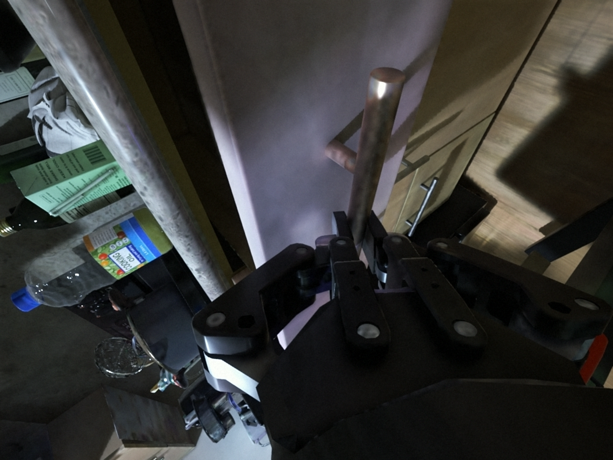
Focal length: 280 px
What's the camera's distance to the green box located at (x=60, y=179)? -> 34.9 cm
Would the gripper have to move left or right to meet the green box located at (x=60, y=179)? -> left
